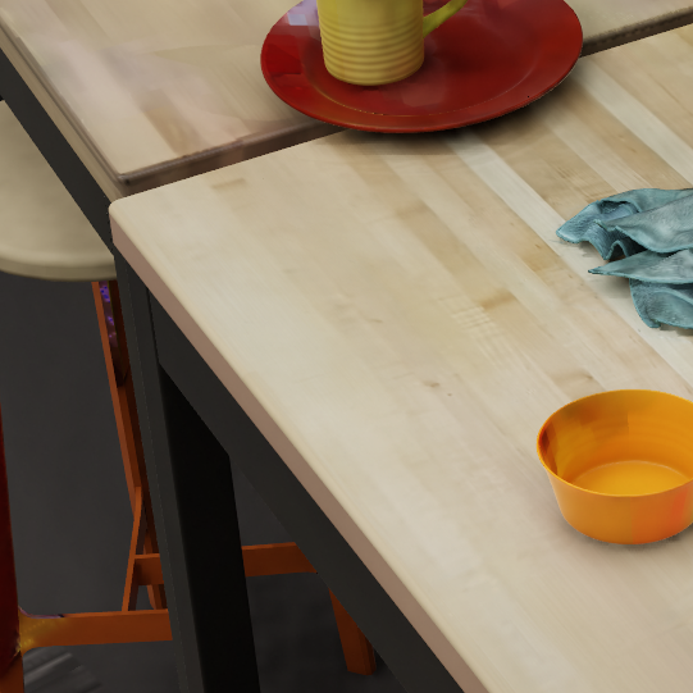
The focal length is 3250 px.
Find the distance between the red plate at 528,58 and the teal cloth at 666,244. That's roughly 33 cm.
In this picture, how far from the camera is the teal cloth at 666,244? The depth is 233 cm.
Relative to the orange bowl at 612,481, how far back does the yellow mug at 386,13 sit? About 41 cm.
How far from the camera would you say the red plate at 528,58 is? About 261 cm.
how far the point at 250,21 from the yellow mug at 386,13 Somewhere around 20 cm.
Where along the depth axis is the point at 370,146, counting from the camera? 254 cm.
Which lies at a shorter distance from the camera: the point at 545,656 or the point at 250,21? The point at 545,656 sits closer.
